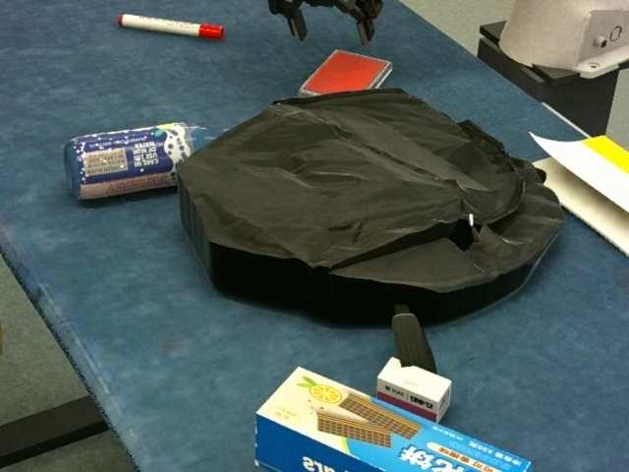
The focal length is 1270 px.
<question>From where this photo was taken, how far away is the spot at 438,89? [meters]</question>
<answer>~1.65 m</answer>
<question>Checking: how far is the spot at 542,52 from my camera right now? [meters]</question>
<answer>~1.70 m</answer>
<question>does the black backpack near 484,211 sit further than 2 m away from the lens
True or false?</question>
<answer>False</answer>
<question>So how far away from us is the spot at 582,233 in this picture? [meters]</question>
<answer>~1.40 m</answer>
